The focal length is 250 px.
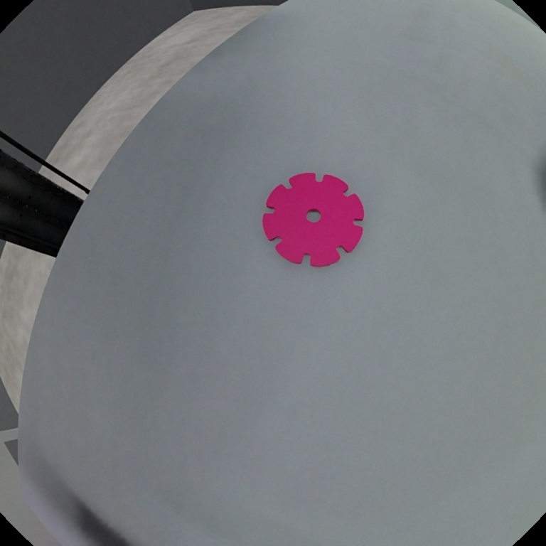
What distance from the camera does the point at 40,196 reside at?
12.85 inches

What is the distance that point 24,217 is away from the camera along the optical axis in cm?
30.9

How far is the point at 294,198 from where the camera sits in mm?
81

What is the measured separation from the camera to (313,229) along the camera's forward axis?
0.254 ft

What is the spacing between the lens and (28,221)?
323mm

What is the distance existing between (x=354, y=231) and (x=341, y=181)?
0.019 m

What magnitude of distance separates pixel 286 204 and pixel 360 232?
1.02 inches

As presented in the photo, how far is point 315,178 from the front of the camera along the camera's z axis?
0.266ft

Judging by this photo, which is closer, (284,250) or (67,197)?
(284,250)

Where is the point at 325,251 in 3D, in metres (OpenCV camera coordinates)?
(0.016, -0.007, 0.075)

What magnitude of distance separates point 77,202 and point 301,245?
53.8 centimetres

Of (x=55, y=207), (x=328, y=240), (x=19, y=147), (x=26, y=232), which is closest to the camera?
(x=328, y=240)

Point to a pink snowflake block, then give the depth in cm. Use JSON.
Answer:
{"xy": [291, 224], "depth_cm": 7.9}

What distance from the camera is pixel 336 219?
7.7cm

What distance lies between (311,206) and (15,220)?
1.835ft

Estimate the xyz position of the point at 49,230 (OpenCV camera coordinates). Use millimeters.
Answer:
(-480, -91, 380)

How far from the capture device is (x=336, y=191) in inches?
3.10

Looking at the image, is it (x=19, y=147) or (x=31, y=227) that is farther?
(x=31, y=227)
